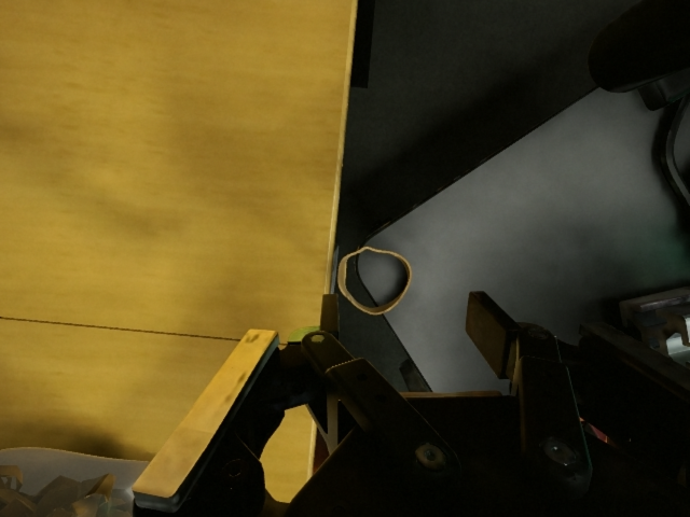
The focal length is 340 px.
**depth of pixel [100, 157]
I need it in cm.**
Approximately 20.9 centimeters.

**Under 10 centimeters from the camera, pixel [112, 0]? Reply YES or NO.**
NO.

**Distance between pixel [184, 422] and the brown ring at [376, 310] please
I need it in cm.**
Approximately 14.1 centimeters.

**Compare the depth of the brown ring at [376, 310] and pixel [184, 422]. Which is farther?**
The brown ring at [376, 310].

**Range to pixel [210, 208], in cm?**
Approximately 21.2 centimeters.

